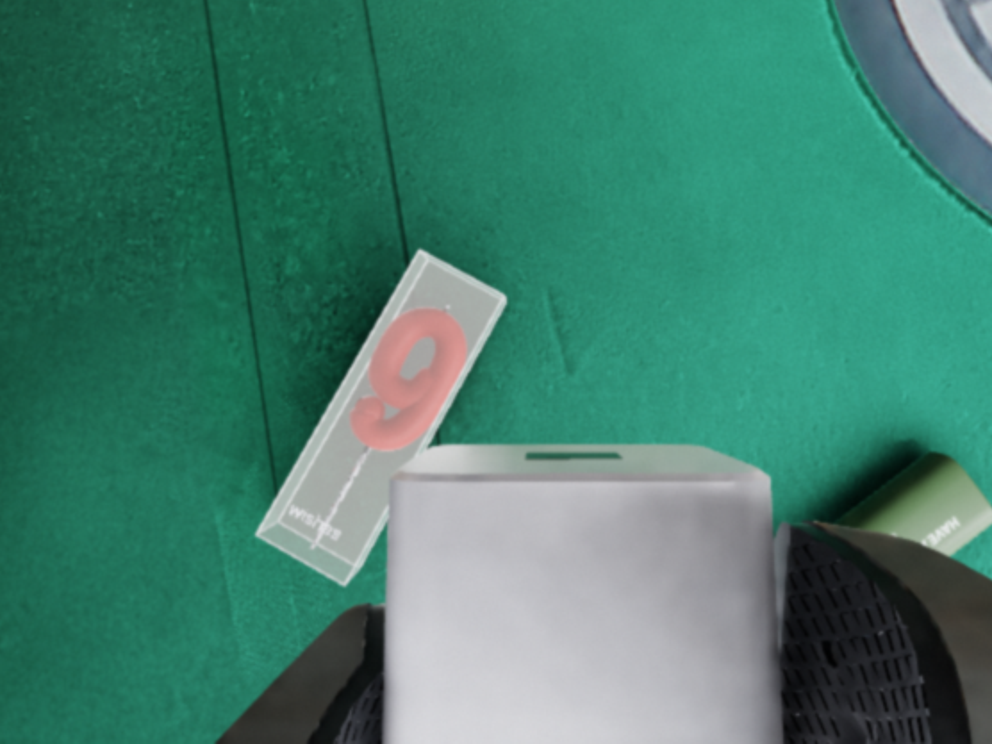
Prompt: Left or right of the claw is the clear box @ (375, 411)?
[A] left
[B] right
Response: A

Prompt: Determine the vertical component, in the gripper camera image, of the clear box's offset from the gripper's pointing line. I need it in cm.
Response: 1.3 centimeters up

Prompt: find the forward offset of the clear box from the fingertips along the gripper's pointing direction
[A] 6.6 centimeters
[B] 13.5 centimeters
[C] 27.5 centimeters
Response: A

